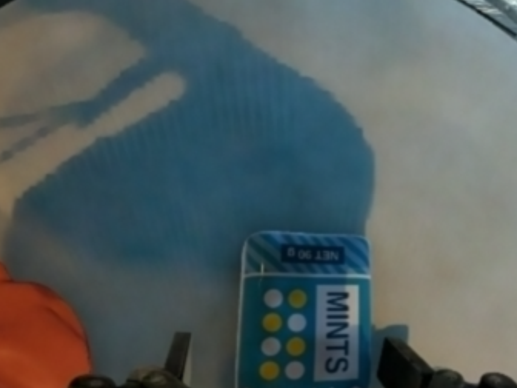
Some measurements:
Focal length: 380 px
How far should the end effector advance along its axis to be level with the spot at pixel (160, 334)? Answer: 2 centimetres.
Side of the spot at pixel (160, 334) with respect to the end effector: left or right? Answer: Left.
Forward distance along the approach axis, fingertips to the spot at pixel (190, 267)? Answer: 4 centimetres.
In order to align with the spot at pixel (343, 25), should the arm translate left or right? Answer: Right.
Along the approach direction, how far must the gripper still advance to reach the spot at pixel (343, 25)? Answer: 11 centimetres.
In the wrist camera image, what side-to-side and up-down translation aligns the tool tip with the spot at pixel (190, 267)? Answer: 5 centimetres to the left, then 3 centimetres up.
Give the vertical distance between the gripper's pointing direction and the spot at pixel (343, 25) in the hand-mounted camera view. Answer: 19 centimetres up.
